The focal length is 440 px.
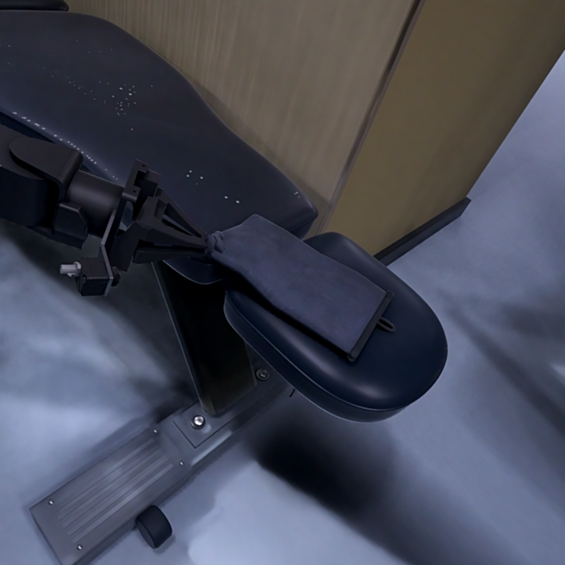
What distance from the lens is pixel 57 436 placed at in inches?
29.82

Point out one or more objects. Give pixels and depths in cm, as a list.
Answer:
- dark grey cloth (326, 287): 49.8 cm

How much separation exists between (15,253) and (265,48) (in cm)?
70.7

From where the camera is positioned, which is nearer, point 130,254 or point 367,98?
point 130,254

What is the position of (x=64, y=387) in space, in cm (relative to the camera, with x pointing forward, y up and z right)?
(81.8, -19.5, -40.3)

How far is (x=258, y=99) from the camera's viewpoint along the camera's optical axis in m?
0.814

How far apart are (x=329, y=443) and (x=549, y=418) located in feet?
1.963

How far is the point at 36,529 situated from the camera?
660 mm

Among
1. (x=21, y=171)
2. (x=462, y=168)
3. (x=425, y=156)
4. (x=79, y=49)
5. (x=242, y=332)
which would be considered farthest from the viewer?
(x=462, y=168)

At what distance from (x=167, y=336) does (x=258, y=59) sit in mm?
577

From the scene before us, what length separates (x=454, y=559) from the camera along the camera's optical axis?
792 millimetres

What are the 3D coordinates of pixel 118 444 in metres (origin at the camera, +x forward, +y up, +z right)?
(0.775, -0.283, -0.288)

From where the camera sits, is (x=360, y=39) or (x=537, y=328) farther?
(x=537, y=328)

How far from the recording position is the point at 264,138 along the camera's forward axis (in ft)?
2.758

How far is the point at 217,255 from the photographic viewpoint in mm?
472

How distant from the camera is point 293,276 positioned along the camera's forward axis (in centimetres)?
49.5

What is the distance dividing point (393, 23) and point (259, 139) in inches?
12.87

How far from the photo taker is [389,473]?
87.3 cm
